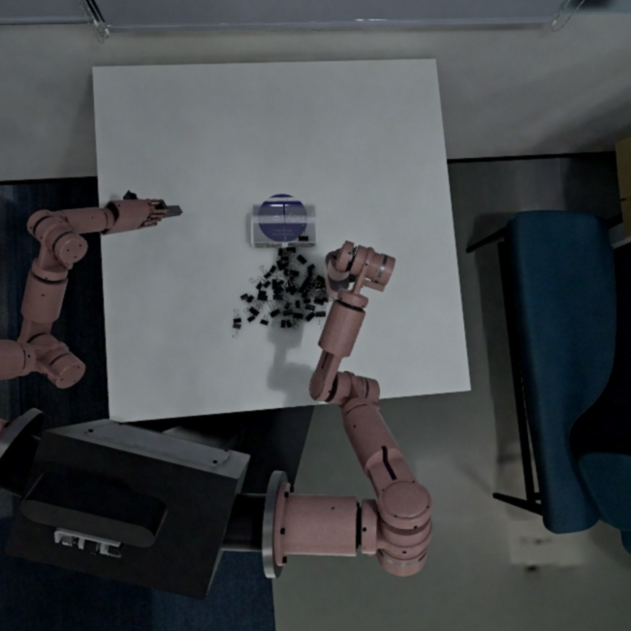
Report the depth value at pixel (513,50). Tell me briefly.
1.49 m, roughly.
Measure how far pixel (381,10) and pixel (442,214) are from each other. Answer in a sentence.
I'd say 0.50 m.
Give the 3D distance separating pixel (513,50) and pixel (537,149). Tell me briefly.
~0.78 m
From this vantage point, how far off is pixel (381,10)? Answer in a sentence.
The camera is 1.26 m from pixel (381,10).
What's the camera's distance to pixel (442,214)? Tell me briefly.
Roughly 1.42 m from the viewpoint.
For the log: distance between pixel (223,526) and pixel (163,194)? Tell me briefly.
Straight line: 0.89 m.
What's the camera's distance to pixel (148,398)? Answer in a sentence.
It's 1.32 m away.
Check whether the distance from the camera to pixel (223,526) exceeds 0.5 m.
Yep.
